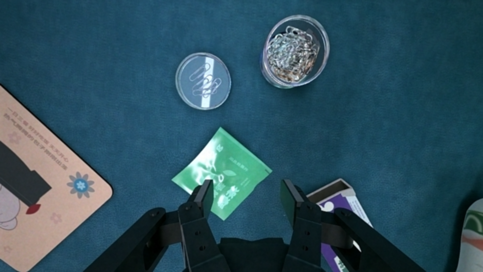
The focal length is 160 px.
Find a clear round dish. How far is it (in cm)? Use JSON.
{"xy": [192, 67], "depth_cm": 17.9}
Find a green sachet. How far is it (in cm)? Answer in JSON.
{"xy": [220, 160], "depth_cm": 19.3}
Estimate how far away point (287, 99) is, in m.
0.188
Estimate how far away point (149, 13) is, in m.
0.169
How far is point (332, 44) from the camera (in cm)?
17.7
